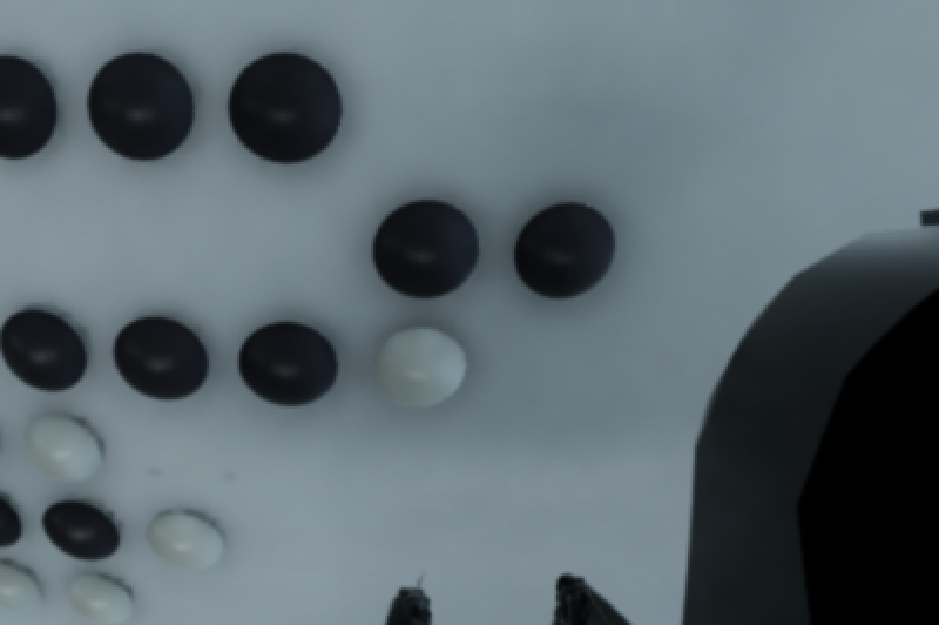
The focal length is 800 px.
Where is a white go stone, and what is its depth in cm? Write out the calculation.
Position in the image: (426, 360)
Endpoints: (373, 367), (464, 367)
Apparent size = 464 - 373 = 91 px
True size: about 1.7 cm
Depth = focal length * true size / apparent size = 800 * 1.7 / 91 = 14.9 cm
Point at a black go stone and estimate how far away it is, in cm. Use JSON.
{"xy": [78, 527], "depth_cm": 15.6}
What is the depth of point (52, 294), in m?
0.141
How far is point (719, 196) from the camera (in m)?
0.133
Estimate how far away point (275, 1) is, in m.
0.122
